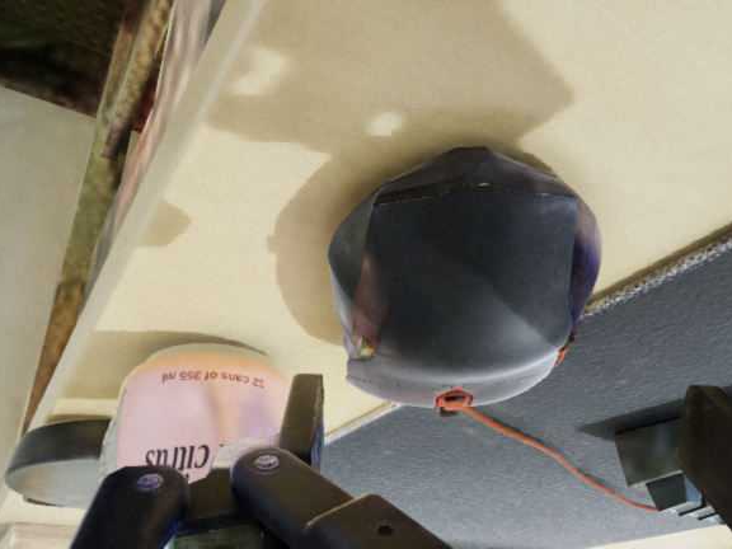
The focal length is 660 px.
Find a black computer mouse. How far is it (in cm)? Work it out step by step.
Position in the image: (482, 285)
Edge pixels: (331, 237), (576, 322)
Apparent size = √((576 - 331)² + (322 - 237)²) = 259 px
Actual size ≈ 6.2 cm
Distance = focal length × actual size / apparent size = 660 × 6.2 / 259 = 15.8 cm
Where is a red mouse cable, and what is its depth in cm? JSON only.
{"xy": [549, 450], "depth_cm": 33.2}
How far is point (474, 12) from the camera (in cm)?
11.9
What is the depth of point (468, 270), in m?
0.15
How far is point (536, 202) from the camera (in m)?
0.14
